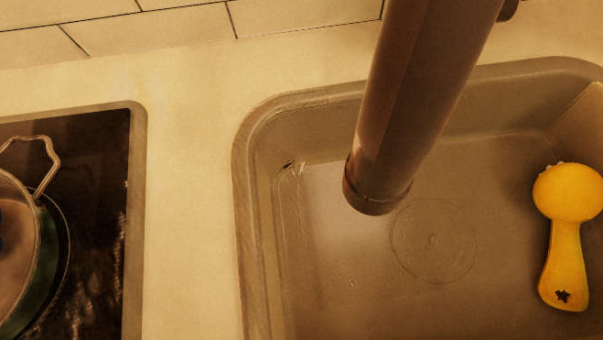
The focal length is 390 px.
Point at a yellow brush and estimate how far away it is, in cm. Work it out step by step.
Position in the image: (564, 204)
Edges: (550, 305), (575, 163)
Size in the image = √((575 - 550)² + (305 - 163)²) = 144 px
True size ≈ 9.0 cm
Distance = focal length × true size / size in the image = 390 × 9.0 / 144 = 24.4 cm
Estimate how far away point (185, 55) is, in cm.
26.1
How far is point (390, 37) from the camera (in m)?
0.076
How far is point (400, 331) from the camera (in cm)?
24.4
